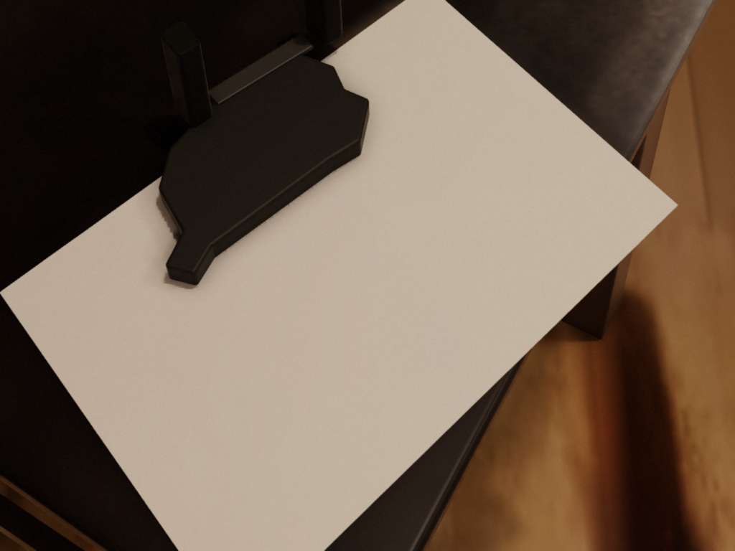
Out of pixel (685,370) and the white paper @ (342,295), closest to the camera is the white paper @ (342,295).
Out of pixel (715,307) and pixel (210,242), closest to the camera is pixel (210,242).
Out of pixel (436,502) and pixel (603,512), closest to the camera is pixel (436,502).
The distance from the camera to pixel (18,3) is 36.7 inches.
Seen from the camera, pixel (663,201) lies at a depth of 34.2 inches.
